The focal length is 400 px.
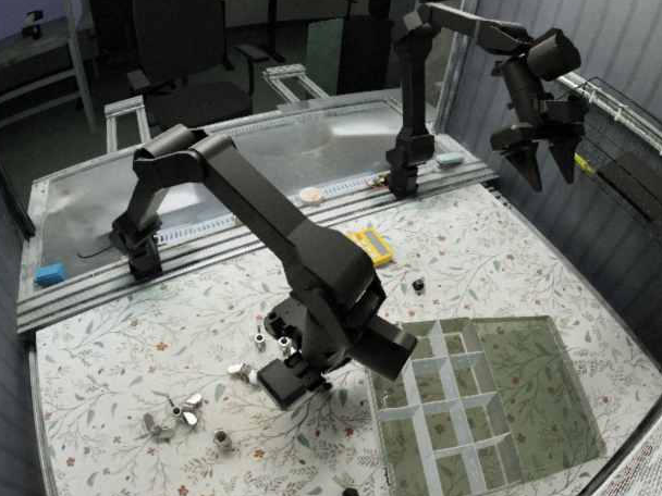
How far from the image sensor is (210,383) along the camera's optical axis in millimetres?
588

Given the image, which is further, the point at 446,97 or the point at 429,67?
the point at 429,67

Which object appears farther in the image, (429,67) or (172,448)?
(429,67)

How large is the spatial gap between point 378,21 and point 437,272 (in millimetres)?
1240

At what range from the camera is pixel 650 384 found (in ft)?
1.96

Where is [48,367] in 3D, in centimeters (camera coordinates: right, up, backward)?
(-51.4, -20.4, -56.8)

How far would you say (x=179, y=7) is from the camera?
1.66 m

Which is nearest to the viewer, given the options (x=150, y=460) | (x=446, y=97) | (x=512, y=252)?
(x=150, y=460)

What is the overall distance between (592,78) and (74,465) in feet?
3.92

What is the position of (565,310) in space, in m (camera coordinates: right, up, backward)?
(0.494, -0.127, -0.727)

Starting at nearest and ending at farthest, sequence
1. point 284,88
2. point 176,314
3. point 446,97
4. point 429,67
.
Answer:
point 176,314 → point 446,97 → point 284,88 → point 429,67

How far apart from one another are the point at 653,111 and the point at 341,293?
29.02 inches

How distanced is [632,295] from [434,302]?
19.78 inches

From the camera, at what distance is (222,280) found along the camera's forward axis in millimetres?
734

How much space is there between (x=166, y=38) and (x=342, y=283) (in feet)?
6.37

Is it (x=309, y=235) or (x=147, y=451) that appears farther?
(x=147, y=451)

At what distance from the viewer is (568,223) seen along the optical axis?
0.87 m

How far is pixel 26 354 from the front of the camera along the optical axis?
0.63m

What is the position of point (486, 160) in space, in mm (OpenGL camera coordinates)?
(448, 260, -1077)

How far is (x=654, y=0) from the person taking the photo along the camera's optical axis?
472 millimetres

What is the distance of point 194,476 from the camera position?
1.578ft

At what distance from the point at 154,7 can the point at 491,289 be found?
6.379ft

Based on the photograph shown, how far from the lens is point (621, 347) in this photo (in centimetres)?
66.3
